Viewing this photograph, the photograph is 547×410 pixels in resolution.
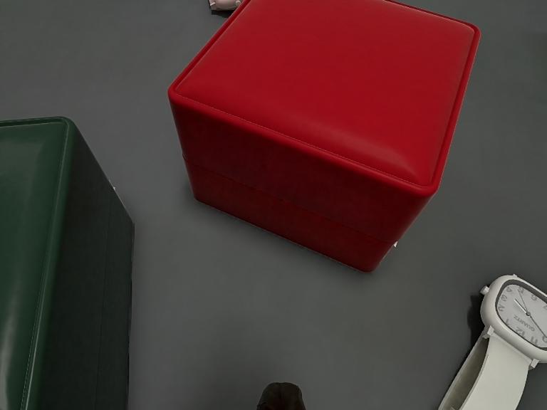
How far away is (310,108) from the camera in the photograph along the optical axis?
133mm

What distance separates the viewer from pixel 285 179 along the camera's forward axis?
0.489ft

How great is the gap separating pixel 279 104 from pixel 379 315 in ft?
0.354

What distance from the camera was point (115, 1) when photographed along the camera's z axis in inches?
11.43

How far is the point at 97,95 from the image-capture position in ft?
0.787

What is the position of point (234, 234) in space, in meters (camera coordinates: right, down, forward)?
(-0.020, 0.015, 0.194)

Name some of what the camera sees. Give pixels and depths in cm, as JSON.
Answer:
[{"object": "red watch case", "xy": [354, 105], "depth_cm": 13.5}]

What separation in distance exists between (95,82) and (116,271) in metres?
0.147

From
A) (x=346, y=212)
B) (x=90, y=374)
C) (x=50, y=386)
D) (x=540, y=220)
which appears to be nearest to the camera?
(x=50, y=386)

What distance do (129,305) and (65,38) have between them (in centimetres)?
20.5

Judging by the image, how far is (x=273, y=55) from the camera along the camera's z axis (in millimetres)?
146

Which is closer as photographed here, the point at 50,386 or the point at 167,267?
the point at 50,386

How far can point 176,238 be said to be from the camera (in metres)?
0.192

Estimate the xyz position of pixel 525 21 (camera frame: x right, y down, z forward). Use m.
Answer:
(0.199, -0.145, 0.299)

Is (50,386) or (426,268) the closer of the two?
(50,386)

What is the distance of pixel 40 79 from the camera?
0.245 meters

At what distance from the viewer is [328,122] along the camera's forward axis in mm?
131

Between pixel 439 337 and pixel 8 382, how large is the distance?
162 millimetres
